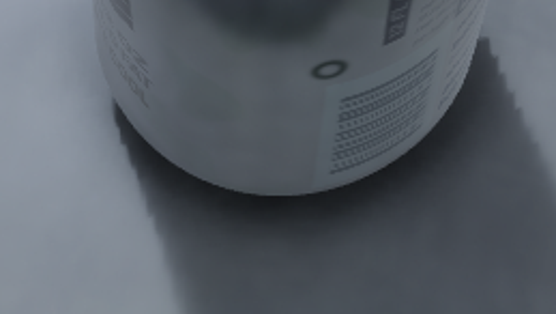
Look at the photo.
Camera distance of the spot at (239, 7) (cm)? 21.9 cm
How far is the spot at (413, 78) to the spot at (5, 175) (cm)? 7.7 cm
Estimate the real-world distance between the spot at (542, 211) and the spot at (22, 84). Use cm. 9.3 cm
